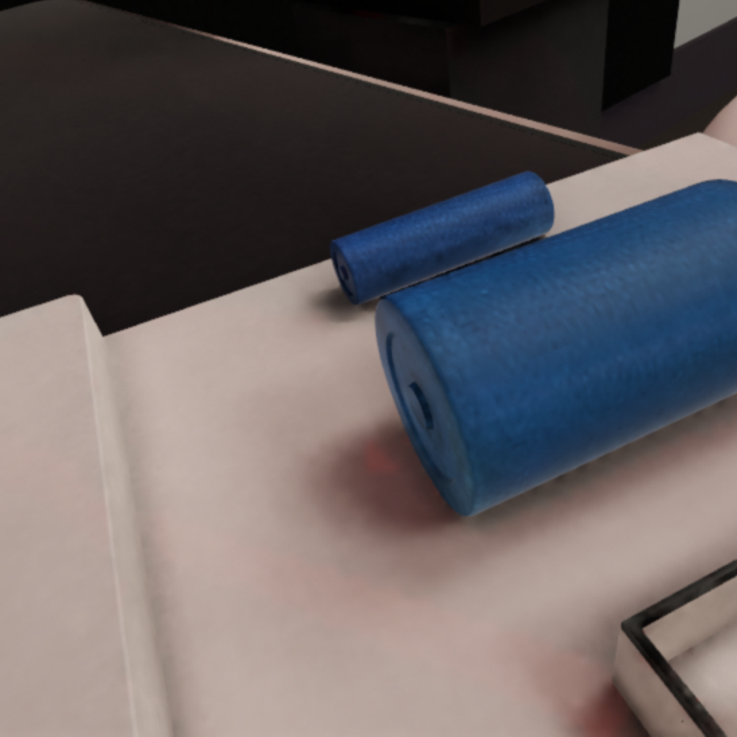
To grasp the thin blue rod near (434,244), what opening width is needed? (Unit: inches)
0.6 inches
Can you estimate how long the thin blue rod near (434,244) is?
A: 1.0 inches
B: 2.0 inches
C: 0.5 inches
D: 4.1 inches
B: 2.0 inches
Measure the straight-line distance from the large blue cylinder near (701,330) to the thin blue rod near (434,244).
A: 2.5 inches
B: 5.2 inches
A: 2.5 inches
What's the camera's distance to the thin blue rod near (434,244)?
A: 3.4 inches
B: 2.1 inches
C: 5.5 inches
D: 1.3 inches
C: 5.5 inches
